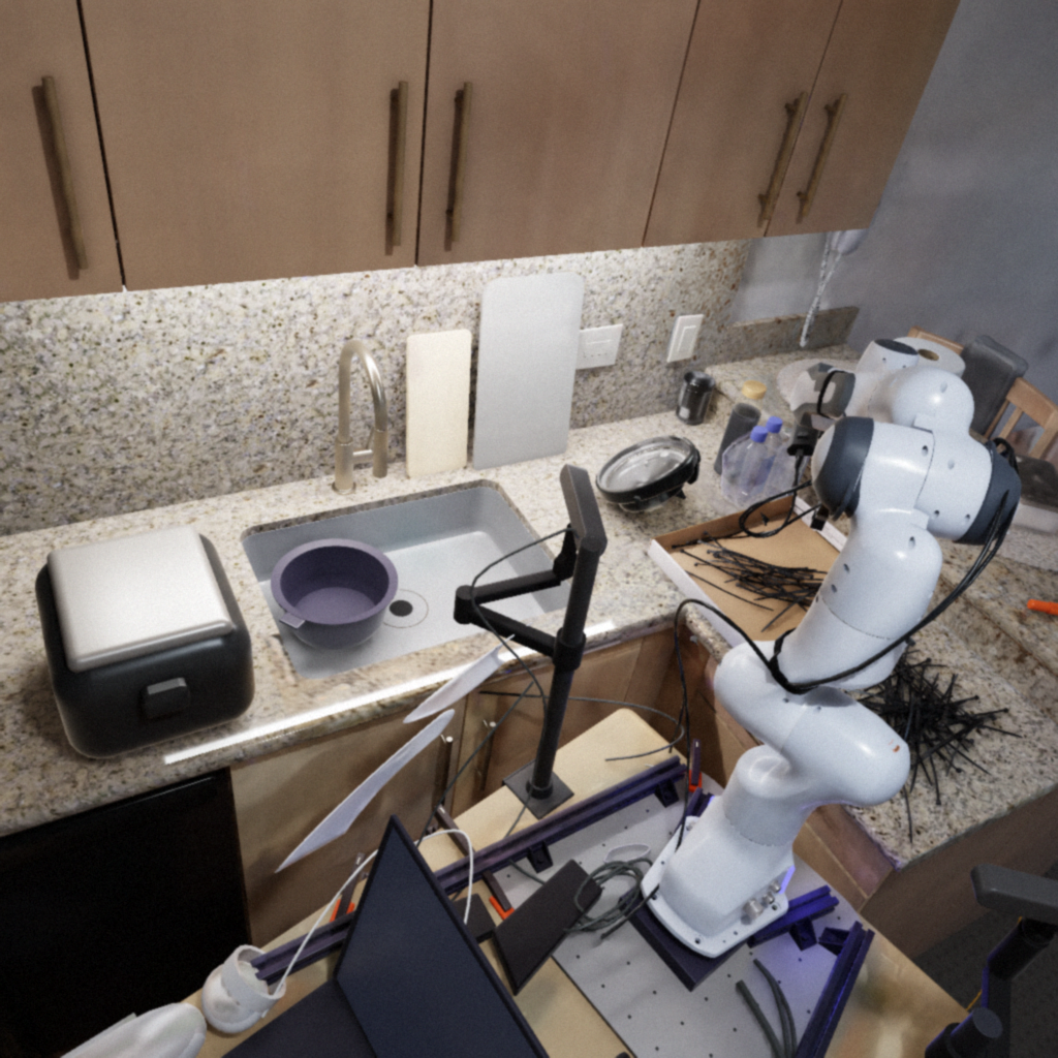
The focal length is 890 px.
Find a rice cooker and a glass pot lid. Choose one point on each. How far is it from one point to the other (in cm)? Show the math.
Rice cooker: pixel (142, 670), depth: about 118.6 cm
Glass pot lid: pixel (668, 460), depth: about 191.8 cm
Gap across the image: about 88.1 cm
Depth gap = 191.8 - 118.6 = 73.2 cm
Straight-line distance = sqrt(gap across the image^2 + depth gap^2) = sqrt(88.1^2 + 73.2^2) = 114.5 cm
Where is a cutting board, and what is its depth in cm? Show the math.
Pixel: (518, 317)
Edges: (523, 461), (533, 274)
Size in pixels = sqrt((533 - 523)^2 + (461 - 274)^2) = 187 px
Real size: about 40.9 cm
Depth = focal length * real size / size in pixels = 890 * 40.9 / 187 = 194.7 cm
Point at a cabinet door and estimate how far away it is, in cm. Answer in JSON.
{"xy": [736, 158], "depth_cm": 147.5}
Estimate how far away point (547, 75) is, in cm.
123.0
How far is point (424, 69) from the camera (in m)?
1.146
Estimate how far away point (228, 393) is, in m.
1.634
